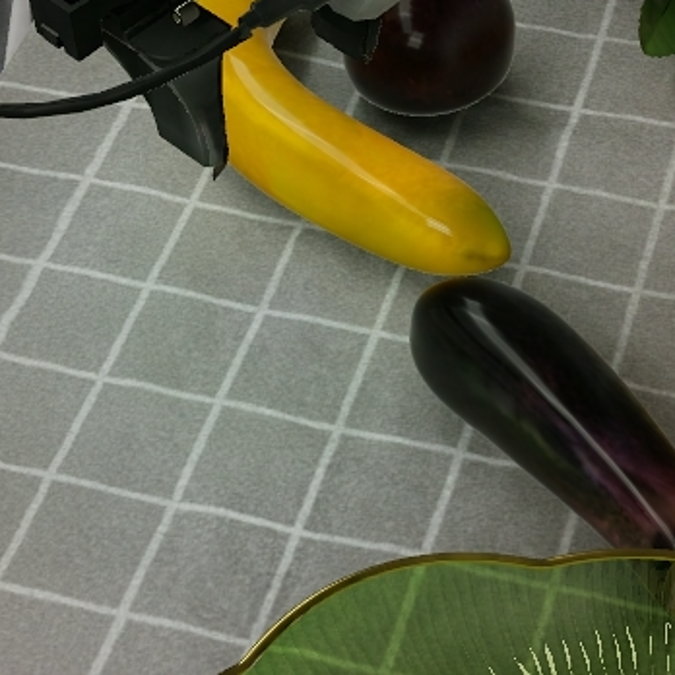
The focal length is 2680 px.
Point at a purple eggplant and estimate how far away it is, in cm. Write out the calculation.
Position in the image: (625, 485)
Edges: (539, 482), (624, 382)
Apparent span = √((624 - 539)² + (482 - 382)²) = 131 px
Real span ≈ 3.9 cm
Distance from the camera = focal length × real span / apparent span = 2680 × 3.9 / 131 = 79.8 cm
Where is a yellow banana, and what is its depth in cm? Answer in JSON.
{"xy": [363, 196], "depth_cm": 88.7}
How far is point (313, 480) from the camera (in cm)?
82.0
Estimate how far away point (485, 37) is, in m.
0.935
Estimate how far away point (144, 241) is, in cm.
90.7
